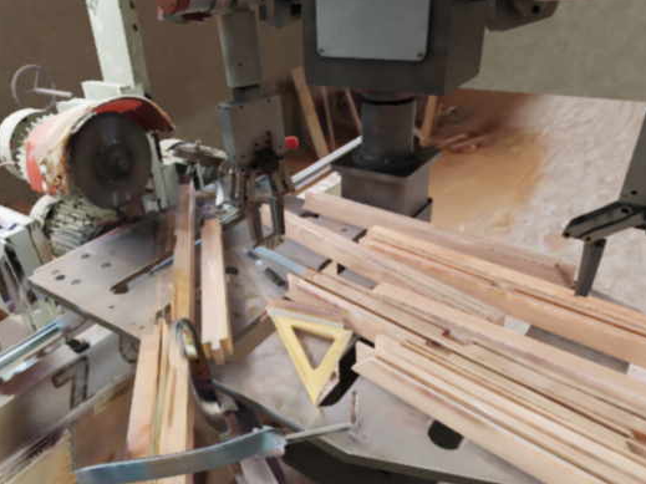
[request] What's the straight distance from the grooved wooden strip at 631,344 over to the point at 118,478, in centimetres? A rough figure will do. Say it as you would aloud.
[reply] sixty centimetres
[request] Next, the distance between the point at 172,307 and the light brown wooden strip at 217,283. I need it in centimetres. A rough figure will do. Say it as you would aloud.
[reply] eleven centimetres
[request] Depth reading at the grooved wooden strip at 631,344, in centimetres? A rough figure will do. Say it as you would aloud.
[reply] sixty-four centimetres
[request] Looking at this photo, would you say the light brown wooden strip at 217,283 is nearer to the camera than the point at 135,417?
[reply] no
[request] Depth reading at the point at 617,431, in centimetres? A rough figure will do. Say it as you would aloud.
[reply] fifty-two centimetres
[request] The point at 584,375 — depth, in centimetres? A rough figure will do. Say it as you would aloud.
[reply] fifty-eight centimetres
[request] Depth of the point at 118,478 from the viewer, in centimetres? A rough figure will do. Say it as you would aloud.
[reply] forty centimetres
